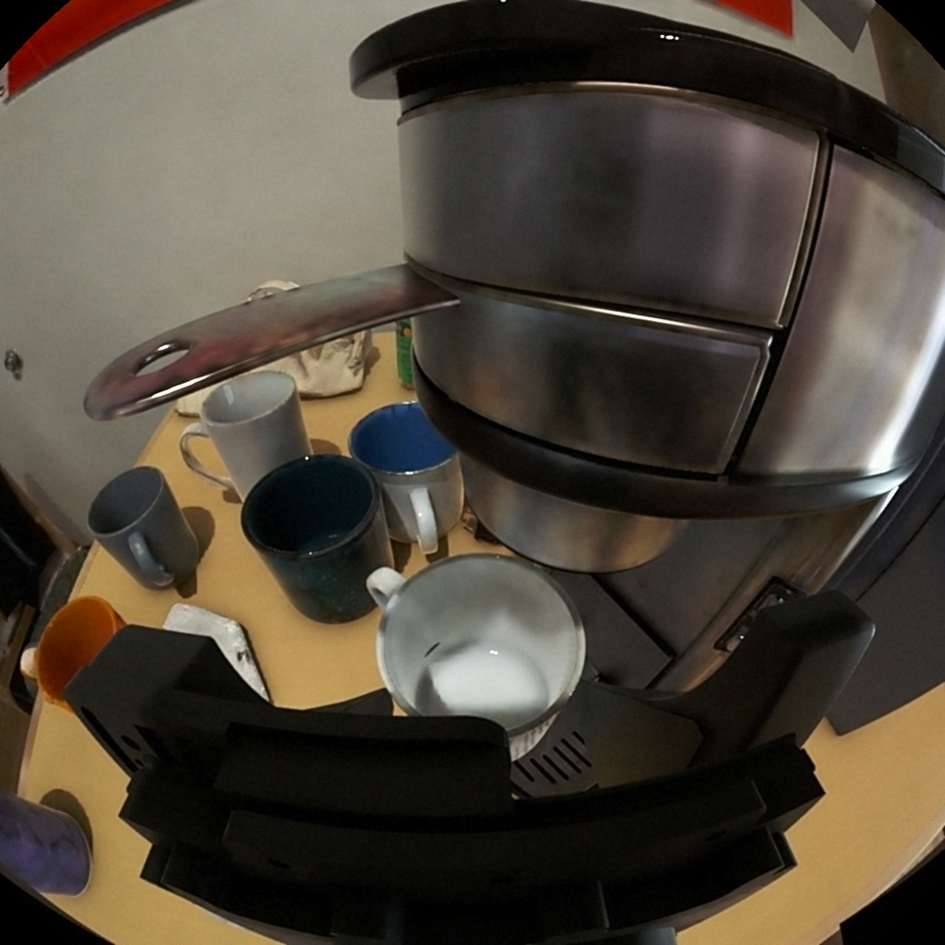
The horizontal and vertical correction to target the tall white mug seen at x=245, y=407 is 21.6cm left and 5.7cm up.
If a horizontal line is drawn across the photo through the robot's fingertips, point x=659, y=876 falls below it.
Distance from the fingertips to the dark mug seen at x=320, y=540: 26.0cm.
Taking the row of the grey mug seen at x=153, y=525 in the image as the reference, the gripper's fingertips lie below it.
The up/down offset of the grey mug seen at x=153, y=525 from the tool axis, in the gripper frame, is 1.1cm down.
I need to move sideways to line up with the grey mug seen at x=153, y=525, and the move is 26.0cm left.
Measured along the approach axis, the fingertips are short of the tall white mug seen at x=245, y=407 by 26.9cm.
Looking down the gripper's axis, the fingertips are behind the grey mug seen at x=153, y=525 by 14.8cm.
